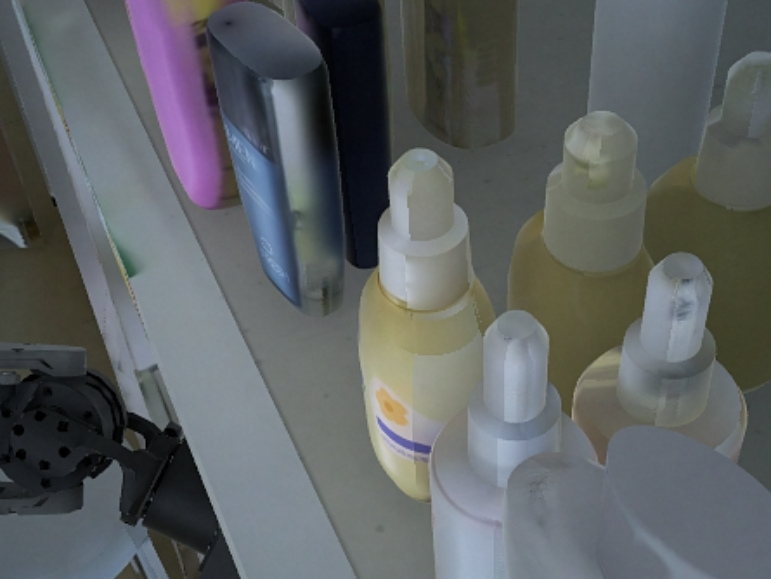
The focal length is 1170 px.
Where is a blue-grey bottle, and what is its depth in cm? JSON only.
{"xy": [271, 149], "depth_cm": 36.8}
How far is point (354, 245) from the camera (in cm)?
43.0
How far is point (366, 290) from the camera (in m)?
0.345
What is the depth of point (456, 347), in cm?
31.9
